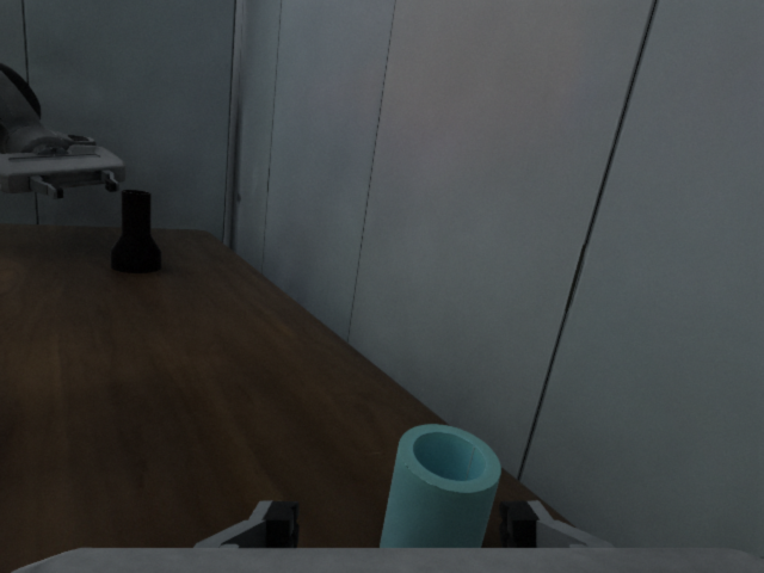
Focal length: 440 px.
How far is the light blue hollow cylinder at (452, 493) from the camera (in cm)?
25.8
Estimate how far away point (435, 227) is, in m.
0.572
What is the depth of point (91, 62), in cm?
92.9
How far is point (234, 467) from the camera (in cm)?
34.2
